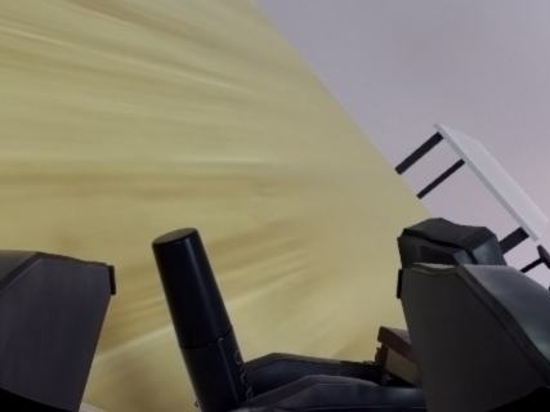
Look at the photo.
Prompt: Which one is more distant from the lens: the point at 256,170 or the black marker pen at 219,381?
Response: the point at 256,170

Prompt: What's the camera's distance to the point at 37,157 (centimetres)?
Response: 36.4 centimetres

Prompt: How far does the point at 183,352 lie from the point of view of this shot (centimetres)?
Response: 15.5 centimetres

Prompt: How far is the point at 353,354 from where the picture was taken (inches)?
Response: 19.6 inches

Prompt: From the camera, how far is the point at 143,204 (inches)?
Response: 16.4 inches

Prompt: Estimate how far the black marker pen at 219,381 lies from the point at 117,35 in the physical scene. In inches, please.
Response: 20.4 inches

